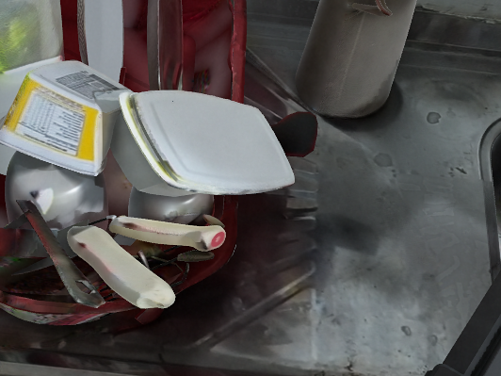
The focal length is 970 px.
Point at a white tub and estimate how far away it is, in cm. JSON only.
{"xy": [185, 155], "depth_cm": 83.1}
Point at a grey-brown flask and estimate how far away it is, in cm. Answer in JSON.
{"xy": [336, 62], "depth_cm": 103.9}
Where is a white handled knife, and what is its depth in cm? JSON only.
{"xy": [81, 240], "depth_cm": 84.0}
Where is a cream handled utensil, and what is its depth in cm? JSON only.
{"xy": [213, 235], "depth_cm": 81.8}
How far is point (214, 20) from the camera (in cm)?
112.1
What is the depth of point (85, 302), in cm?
75.9
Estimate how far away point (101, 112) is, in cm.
86.1
